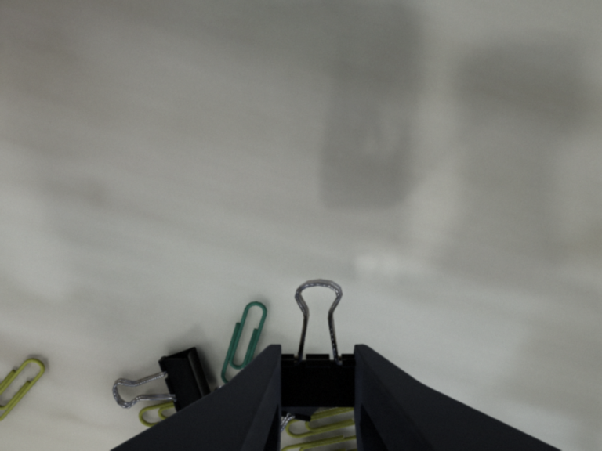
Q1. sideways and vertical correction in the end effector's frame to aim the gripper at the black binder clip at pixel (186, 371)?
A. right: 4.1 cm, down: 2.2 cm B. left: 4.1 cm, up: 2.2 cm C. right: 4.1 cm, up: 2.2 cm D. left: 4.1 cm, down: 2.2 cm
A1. D

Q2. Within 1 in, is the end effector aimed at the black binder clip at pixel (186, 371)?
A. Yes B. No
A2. B

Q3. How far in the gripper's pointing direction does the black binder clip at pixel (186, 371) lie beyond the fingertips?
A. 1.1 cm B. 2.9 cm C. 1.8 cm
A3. B

